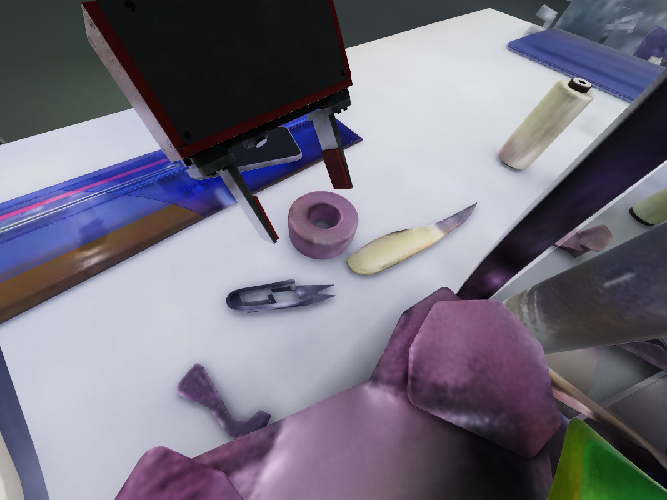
Q: please estimate depth for the cream thread cone seen at [566, 100]
(a) 19 centimeters
(b) 63 centimeters
(c) 11 centimeters
(d) 35 centimeters
A: d
Q: From where this photo was taken, how far away is the spot at pixel [362, 187]?
(a) 37 centimeters
(b) 23 centimeters
A: a
Q: Give me the range from the camera to the thread snips seen at [305, 300].
(a) 16 centimeters
(b) 25 centimeters
A: b
